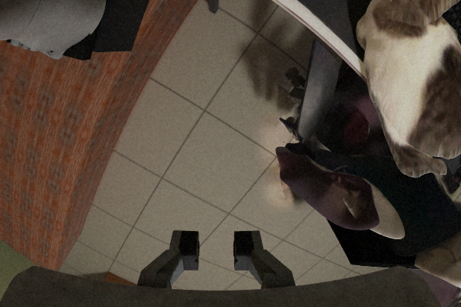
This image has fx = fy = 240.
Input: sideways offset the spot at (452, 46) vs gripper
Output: 13.3 in to the right
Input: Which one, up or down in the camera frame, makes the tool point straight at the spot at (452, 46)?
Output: Up
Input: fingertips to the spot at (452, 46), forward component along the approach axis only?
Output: About 5.5 in
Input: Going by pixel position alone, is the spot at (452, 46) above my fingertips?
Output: Yes
